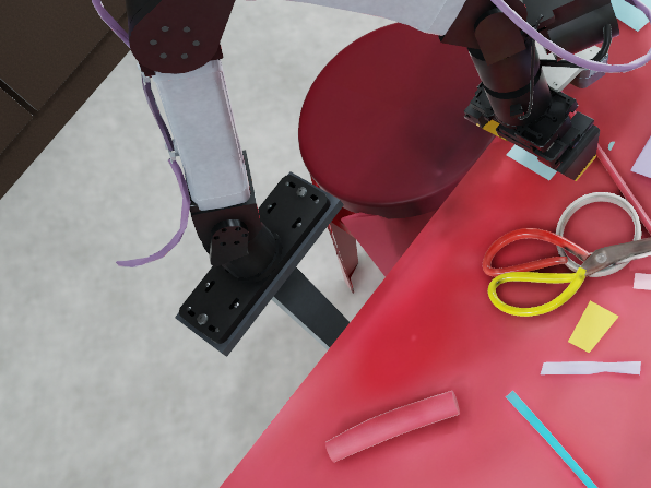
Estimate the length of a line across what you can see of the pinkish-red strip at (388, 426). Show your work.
Physical size: about 13.6 cm
Endpoints: (326, 450), (456, 400)
Size in pixels = sqrt((456 - 326)^2 + (450 - 400)^2) = 139 px
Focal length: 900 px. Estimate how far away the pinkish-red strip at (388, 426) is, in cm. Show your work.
Distance from the camera = focal length * physical size / size in pixels = 900 * 13.6 / 139 = 88.1 cm
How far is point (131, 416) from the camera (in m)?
1.849
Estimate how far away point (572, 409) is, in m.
0.835
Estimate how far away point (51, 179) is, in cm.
222.0
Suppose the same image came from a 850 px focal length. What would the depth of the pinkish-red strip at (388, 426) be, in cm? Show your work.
Distance from the camera = focal length * physical size / size in pixels = 850 * 13.6 / 139 = 83.2 cm
